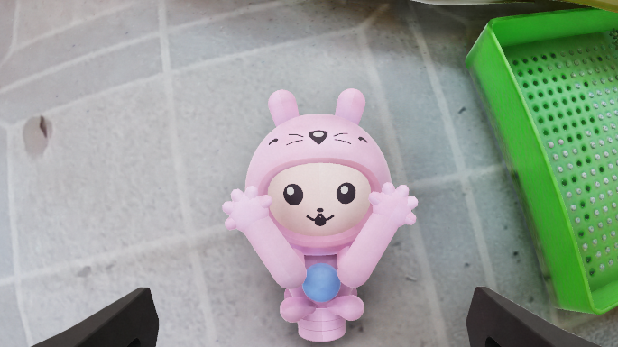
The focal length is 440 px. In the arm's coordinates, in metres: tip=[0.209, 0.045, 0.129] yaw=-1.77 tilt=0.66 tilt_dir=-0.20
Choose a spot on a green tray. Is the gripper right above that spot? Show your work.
Green tray: pixel (579, 189)
Going straight down, the gripper lands at: (312, 298)
Offset right in the picture ~ 0.140 m
Offset up in the picture ~ 0.050 m
Picture right, in the arm's axes = (cos(yaw), sin(yaw)) = (cos(-1.77), sin(-1.77)) = (-0.198, -0.980)
Picture up, in the arm's axes = (-sin(yaw), cos(yaw)) = (0.980, -0.198)
Move = offset right * picture right + offset up * picture up = 0.140 * (-0.198, -0.980) + 0.050 * (0.980, -0.198) = (0.021, -0.147) m
Goal = tip + move = (0.209, 0.045) + (0.021, -0.147) = (0.230, -0.102) m
Distance to move = sqrt(0.021**2 + (-0.147)**2) = 0.148 m
Lined up (within 0.02 m)? 0.148 >= 0.02, so no
